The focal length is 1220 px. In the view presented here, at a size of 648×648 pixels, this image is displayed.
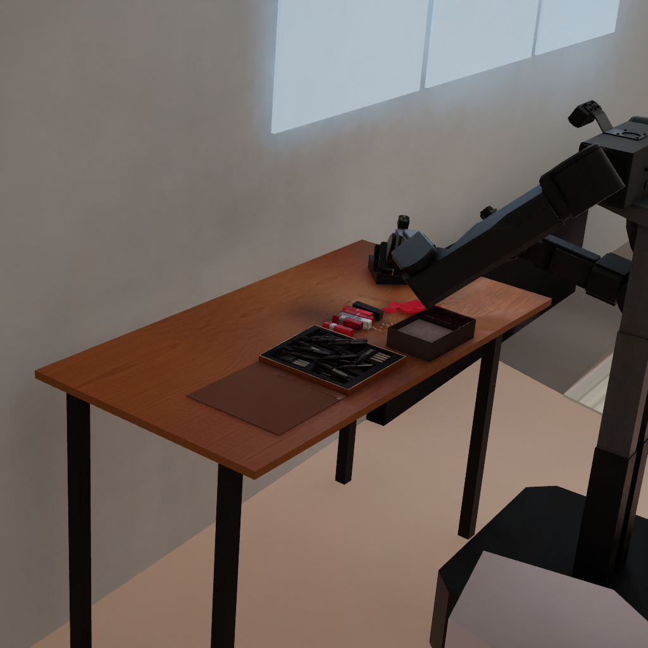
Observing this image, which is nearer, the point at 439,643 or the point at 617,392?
the point at 617,392

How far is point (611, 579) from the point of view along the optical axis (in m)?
2.863

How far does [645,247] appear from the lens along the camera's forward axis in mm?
2525

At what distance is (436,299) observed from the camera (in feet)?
8.239

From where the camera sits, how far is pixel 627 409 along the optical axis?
104.60 inches

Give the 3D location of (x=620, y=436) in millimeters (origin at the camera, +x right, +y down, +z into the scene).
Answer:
(651, 248, 2686)

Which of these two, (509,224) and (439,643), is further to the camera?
(439,643)

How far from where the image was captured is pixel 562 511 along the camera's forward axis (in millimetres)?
3136

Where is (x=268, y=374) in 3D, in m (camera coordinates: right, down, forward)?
(-0.119, 0.108, 2.622)

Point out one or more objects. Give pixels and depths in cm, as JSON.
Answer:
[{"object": "open dark brown box", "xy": [410, 343], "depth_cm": 275.7}]

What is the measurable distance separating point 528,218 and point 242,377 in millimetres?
686

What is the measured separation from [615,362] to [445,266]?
465mm

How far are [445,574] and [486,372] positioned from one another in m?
0.617

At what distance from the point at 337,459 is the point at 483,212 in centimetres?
98.5

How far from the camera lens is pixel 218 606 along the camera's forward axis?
2509 millimetres

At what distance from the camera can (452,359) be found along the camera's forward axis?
2.781 meters

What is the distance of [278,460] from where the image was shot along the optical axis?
7.558ft

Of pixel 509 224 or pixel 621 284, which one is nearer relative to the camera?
pixel 509 224
